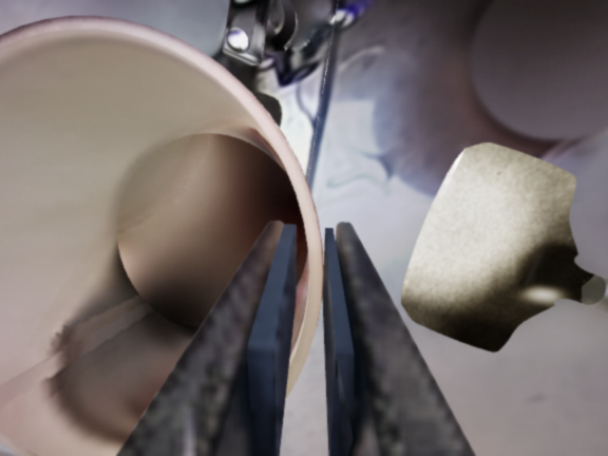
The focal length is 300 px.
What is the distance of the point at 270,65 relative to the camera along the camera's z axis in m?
0.206

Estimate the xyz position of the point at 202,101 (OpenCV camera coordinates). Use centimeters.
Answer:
(-3.2, -4.0, 9.7)

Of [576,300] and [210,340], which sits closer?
[210,340]

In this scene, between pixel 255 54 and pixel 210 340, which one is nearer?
pixel 210 340

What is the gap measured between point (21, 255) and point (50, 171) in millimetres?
31

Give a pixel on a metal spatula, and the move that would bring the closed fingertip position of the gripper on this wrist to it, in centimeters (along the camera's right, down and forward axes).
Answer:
(511, 265), offset (11.8, 1.2, 8.8)

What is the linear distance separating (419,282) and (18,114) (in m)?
0.167

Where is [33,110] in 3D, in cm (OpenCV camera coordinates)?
(-7.8, -3.4, 9.2)

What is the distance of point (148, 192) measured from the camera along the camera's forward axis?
138mm

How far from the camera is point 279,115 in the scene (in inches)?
9.99

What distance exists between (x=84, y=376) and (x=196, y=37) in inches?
8.34

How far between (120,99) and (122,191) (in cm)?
5.1

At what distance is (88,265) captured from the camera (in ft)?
0.423

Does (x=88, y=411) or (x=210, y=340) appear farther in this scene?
(x=88, y=411)

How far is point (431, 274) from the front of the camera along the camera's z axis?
6.10 inches

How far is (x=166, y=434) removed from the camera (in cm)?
2.4

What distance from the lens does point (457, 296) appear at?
0.161 meters

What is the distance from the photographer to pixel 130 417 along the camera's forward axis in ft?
0.316
